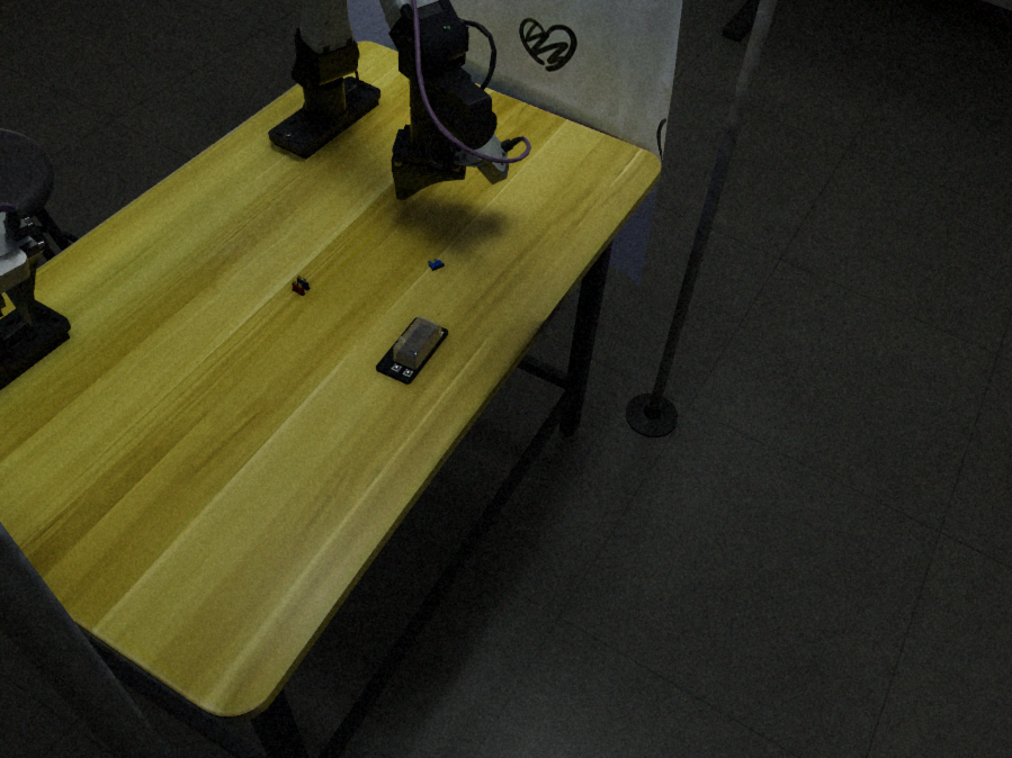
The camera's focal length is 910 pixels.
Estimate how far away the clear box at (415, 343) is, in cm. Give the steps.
Physical span ≈ 7.0 cm
Opposite edges: (400, 363), (434, 320)
Span in pixels = √((434 − 400)² + (363 − 320)²) = 55 px
Depth = focal length × physical span / span in pixels = 910 × 7.0 / 55 = 115.8 cm
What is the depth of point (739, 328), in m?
2.29
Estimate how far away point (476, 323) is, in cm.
122.0
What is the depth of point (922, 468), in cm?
206.2
